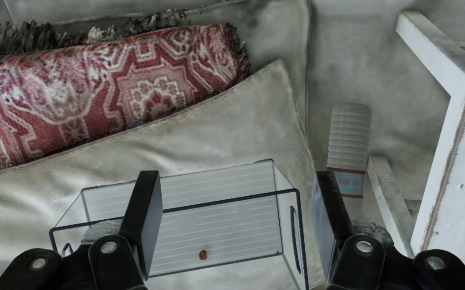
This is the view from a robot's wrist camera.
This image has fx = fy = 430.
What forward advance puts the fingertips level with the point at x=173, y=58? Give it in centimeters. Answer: About 39.9 cm
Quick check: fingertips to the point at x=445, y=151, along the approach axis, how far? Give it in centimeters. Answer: About 23.2 cm
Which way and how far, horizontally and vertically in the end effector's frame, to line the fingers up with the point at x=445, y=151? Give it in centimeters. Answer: Right by 21.4 cm, down by 13.0 cm
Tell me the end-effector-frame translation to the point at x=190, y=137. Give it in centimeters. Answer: Left by 5.4 cm, down by 17.0 cm, forward by 33.0 cm
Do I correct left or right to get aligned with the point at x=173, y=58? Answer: Left
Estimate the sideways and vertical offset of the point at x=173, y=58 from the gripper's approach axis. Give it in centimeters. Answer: Left by 7.8 cm, down by 9.1 cm
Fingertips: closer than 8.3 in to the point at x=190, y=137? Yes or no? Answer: No
